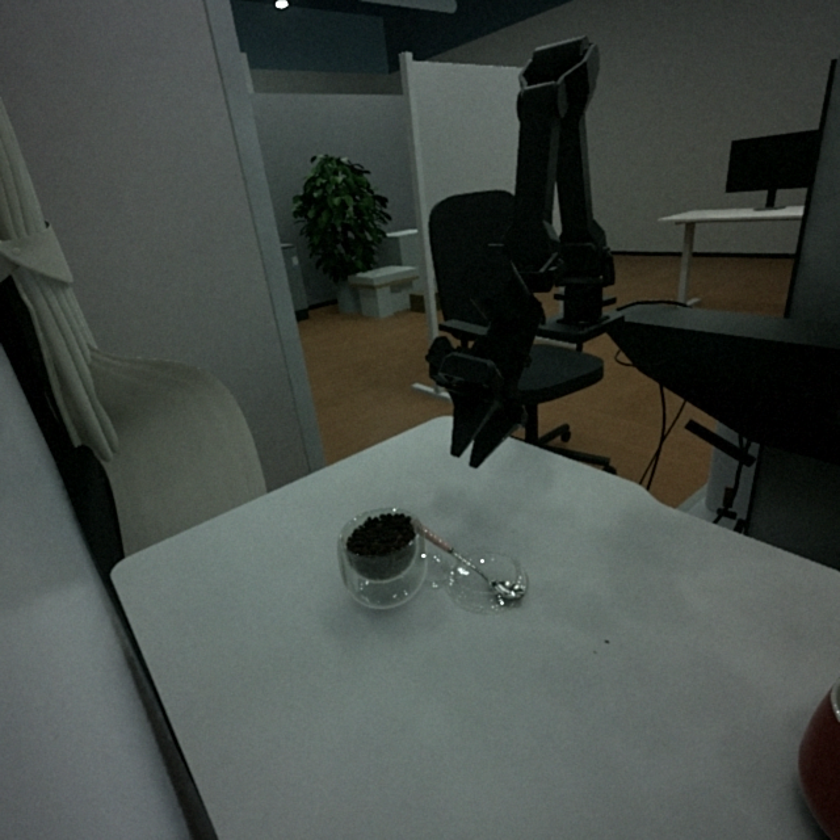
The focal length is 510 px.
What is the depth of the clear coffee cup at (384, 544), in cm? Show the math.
Real size: about 10.6 cm
Endpoints: (371, 510), (407, 600)
Apparent size = sqrt((407 - 371)^2 + (600 - 510)^2) = 97 px
Depth = focal length * real size / apparent size = 510 * 10.6 / 97 = 55.7 cm
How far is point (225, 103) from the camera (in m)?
1.46
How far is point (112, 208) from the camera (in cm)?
135.6
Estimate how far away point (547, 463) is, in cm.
78.6
